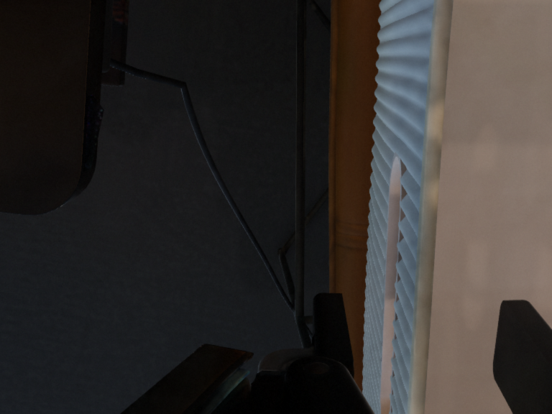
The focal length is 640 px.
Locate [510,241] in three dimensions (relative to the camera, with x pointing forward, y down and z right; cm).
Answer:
(31.3, 1.7, 11.5)

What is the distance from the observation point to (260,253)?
712 millimetres

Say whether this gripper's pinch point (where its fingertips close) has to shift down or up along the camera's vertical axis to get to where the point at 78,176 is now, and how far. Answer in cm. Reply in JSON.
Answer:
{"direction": "up", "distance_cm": 4.1}

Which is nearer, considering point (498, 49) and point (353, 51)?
point (498, 49)

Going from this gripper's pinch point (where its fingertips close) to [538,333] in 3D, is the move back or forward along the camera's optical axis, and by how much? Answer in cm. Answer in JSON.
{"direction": "back", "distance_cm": 2.5}

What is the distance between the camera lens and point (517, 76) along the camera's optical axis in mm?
294

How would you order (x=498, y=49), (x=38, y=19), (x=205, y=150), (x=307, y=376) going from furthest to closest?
(x=205, y=150) > (x=498, y=49) > (x=38, y=19) > (x=307, y=376)

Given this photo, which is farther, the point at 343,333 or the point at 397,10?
the point at 397,10

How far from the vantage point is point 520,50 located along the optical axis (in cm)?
29.1

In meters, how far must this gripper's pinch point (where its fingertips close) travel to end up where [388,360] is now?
0.07

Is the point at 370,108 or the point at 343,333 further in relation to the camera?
the point at 370,108

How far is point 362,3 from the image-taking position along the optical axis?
30.3 cm

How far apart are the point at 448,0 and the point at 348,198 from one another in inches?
8.08

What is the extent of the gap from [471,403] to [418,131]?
0.709 feet

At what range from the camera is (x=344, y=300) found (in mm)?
353

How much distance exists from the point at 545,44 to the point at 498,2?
0.03 m

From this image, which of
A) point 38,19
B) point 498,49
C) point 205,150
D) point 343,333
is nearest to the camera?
point 343,333

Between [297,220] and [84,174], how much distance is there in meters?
0.55

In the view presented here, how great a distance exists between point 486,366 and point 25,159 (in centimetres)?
24.5

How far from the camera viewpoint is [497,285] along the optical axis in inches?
12.56

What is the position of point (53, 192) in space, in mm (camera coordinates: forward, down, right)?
(217, -5, -75)

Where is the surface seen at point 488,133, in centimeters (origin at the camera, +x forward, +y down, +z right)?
(30.0, -3.4, 9.9)

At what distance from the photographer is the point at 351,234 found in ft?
1.13

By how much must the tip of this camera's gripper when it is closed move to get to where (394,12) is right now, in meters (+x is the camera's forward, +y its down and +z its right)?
(0.057, -0.098, 0.005)

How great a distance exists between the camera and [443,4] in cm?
13.8

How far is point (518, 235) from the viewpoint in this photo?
1.026ft

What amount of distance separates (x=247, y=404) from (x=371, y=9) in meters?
0.23
